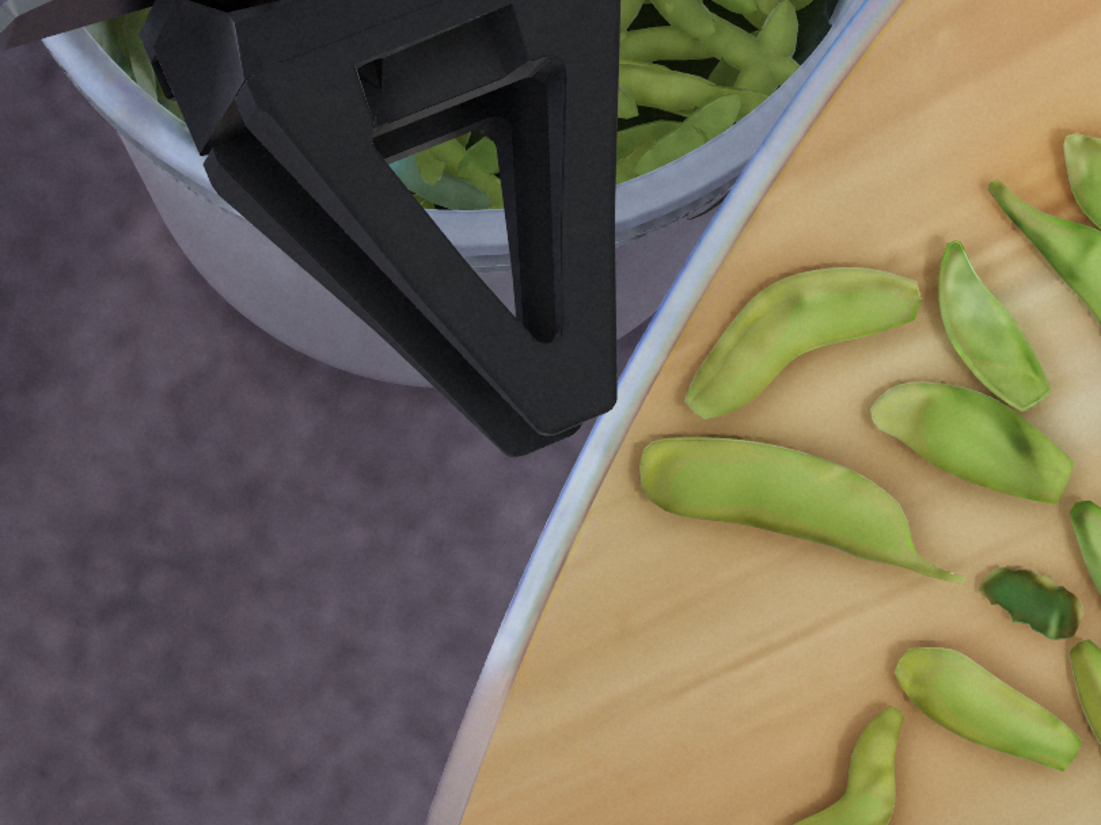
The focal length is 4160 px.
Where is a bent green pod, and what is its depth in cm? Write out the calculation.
Location: (888, 300)
Opposite edges: (695, 376), (896, 275)
Span in the image = √((896 - 695)² + (376 - 275)²) = 225 px
True span ≈ 4.6 cm
Distance = focal length · true span / span in the image = 4160 · 4.6 / 225 = 85.0 cm
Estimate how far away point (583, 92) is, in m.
0.714
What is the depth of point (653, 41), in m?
1.348
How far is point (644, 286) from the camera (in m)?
1.506
